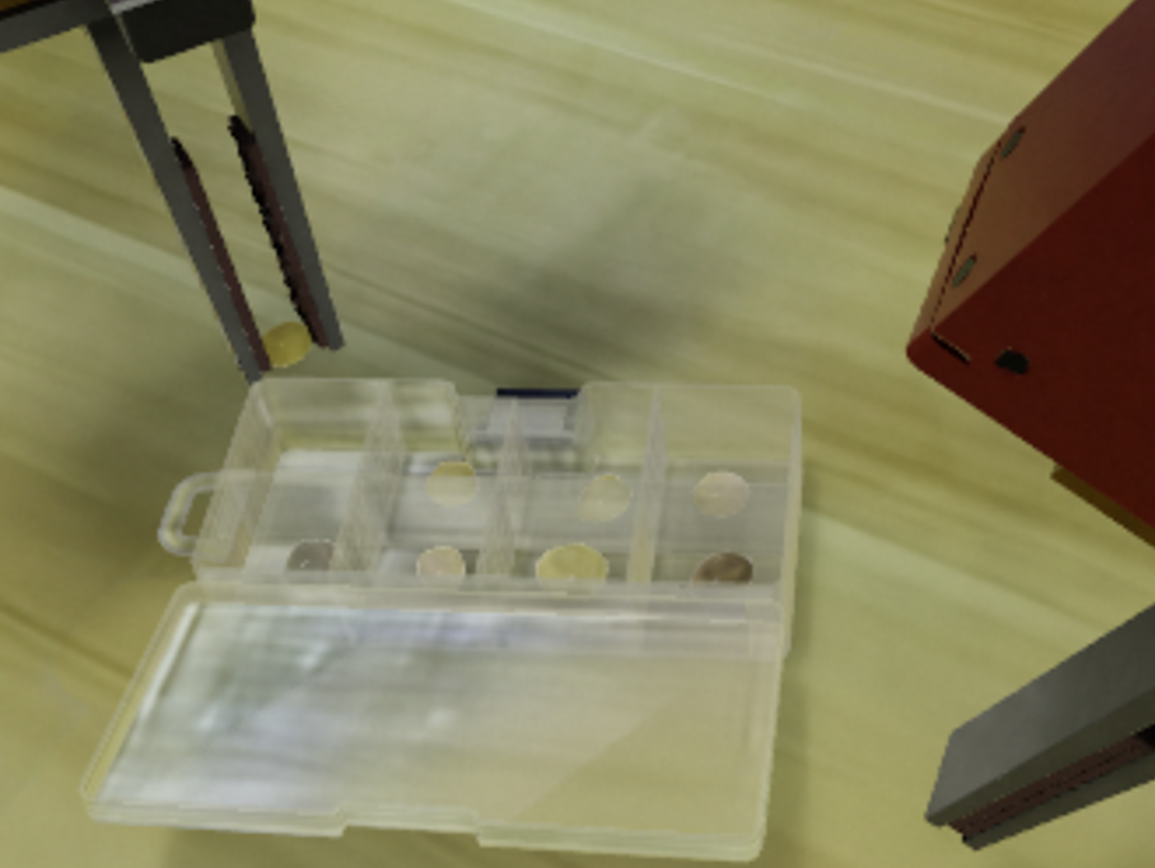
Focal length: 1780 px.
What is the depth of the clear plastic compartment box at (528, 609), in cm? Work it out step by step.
Physical span ≈ 14.1 cm
Endpoints: (175, 588), (790, 625)
Apparent span = √((790 − 175)² + (625 − 588)²) = 616 px
Distance from the camera = focal length × physical span ÷ apparent span = 1780 × 14.1 ÷ 616 = 40.7 cm
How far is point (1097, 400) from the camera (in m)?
0.218
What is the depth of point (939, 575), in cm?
42.7
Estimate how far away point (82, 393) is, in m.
0.491
